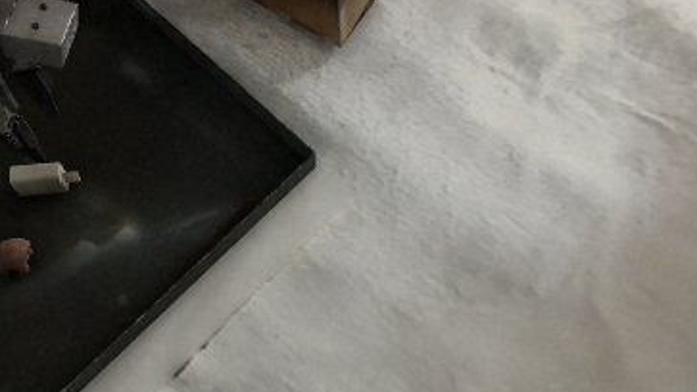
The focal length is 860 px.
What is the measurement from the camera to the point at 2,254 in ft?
2.45

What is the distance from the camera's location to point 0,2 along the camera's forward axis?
60.6cm

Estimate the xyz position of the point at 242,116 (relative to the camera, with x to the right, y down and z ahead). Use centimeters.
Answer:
(-10.5, -7.8, 83.1)

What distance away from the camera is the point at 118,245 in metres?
0.78

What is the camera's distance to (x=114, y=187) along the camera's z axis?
800 mm

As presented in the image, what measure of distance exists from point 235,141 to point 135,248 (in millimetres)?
139

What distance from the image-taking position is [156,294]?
766mm

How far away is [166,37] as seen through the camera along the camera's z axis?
0.86 meters

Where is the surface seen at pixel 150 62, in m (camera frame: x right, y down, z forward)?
(-0.201, -0.135, 0.848)

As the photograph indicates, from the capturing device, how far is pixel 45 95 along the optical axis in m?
0.71

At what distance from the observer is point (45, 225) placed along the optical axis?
0.78m

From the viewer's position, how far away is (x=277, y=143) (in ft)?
2.70

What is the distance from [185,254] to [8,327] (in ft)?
0.55

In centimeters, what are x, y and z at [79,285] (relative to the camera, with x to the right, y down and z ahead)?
(-24.3, 8.0, 76.6)

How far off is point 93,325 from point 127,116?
206 mm

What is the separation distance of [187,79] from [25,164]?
176 mm
